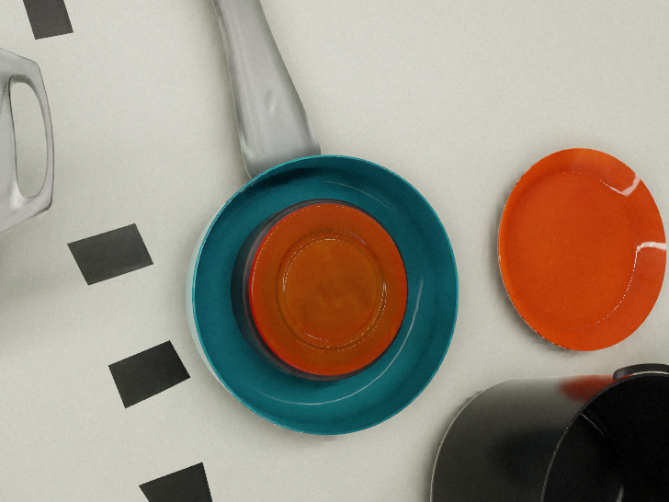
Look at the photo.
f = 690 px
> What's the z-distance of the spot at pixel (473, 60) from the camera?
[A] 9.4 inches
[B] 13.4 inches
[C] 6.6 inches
[B]
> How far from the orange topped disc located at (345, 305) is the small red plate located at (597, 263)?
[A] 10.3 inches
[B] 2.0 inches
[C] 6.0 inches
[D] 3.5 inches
[C]
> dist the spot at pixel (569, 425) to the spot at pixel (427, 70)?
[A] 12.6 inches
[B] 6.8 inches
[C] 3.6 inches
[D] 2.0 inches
[B]
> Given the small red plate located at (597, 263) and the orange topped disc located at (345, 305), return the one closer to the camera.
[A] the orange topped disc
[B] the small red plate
[A]
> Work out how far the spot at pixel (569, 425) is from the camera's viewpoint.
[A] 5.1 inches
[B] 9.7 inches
[B]
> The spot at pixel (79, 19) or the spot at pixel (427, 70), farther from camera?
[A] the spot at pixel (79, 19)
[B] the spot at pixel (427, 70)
[B]
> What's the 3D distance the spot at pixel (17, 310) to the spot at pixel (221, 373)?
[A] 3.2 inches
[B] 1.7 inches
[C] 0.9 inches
[A]
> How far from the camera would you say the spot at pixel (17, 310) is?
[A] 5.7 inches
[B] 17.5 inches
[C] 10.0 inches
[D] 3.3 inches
[C]
